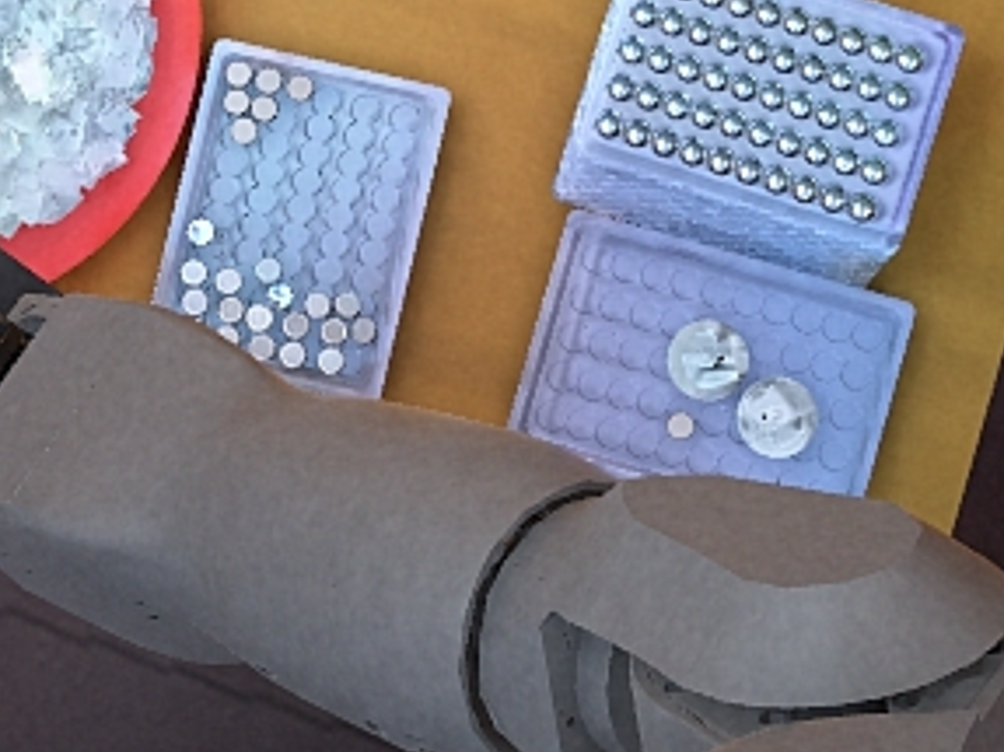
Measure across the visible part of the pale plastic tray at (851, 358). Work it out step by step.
Actual size ≈ 14.5 cm
Edges: (536, 325), (884, 423)
Size in pixels = sqrt((884 - 536)^2 + (423 - 325)^2) = 362 px
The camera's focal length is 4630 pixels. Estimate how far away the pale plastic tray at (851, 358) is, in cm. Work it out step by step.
Distance from the camera = focal length * actual size / size in pixels = 4630 * 14.5 / 362 = 185.5 cm
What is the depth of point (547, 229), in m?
1.90
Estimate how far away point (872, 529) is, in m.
1.32
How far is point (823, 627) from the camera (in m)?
1.29
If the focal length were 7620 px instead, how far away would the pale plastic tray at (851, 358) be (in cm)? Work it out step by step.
Distance from the camera = focal length * actual size / size in pixels = 7620 * 14.5 / 362 = 305.2 cm
